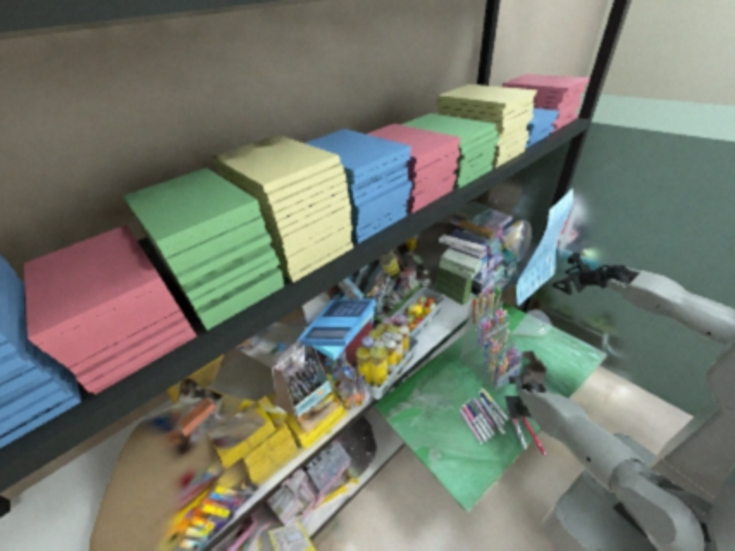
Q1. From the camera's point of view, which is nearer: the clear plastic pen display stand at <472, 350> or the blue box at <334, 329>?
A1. The blue box sits closer.

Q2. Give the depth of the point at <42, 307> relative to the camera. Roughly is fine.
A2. The point at <42, 307> sits about 47 centimetres away.

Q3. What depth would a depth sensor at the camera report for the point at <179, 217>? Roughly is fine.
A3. Depth: 54 centimetres.

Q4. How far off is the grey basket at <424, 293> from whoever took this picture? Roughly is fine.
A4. Roughly 147 centimetres from the viewpoint.

